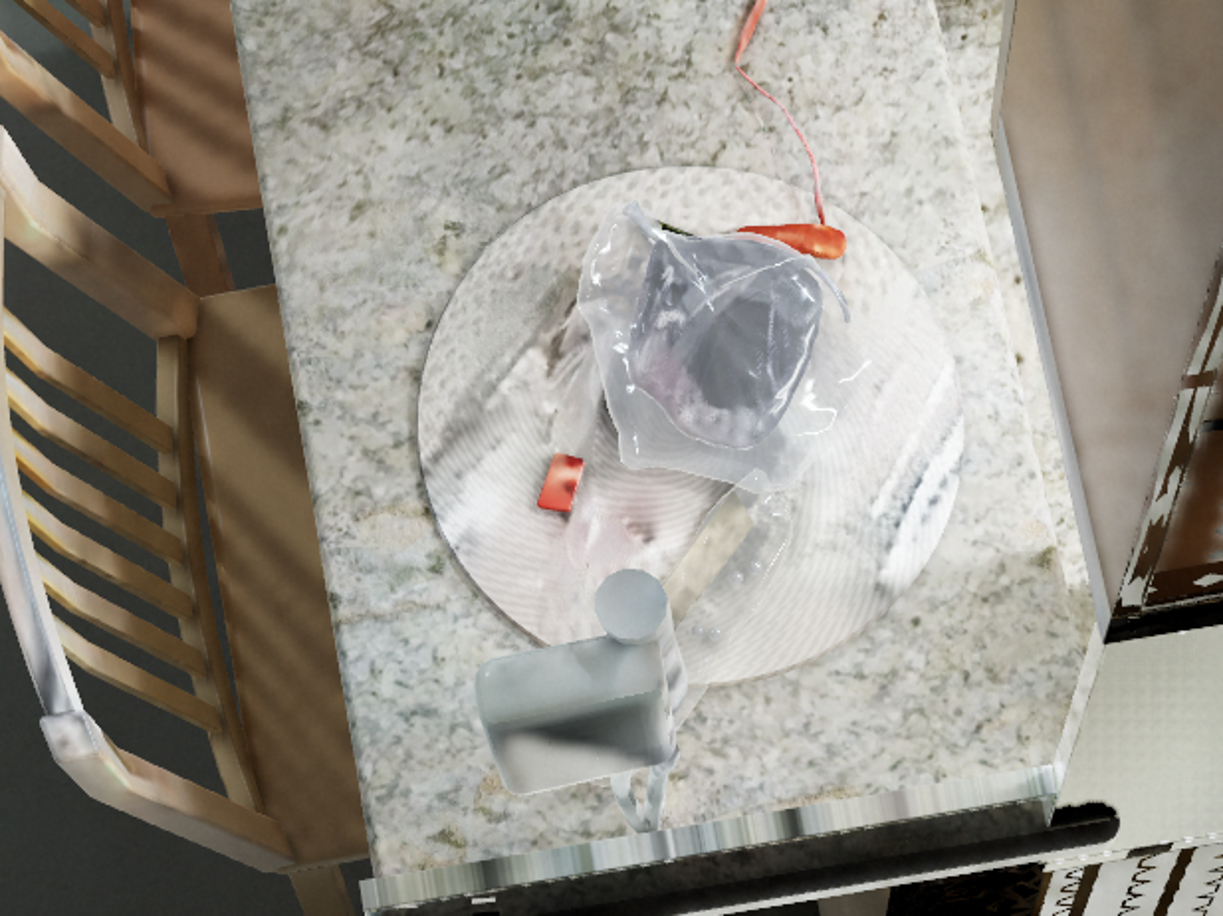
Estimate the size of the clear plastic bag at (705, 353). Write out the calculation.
Real span ≈ 19.7 cm
Edges: (587, 322), (862, 396)
Span in pixels = √((862 − 587)² + (396 − 322)²) = 285 px
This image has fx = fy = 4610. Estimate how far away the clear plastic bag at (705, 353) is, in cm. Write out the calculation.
Depth = focal length × real span / span in pixels = 4610 × 19.7 / 285 = 318.7 cm
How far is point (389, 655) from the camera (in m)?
3.18
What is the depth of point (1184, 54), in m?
2.04
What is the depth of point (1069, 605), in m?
3.17
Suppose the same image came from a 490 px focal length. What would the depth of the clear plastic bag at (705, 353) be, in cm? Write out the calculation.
Depth = focal length × real span / span in pixels = 490 × 19.7 / 285 = 33.9 cm
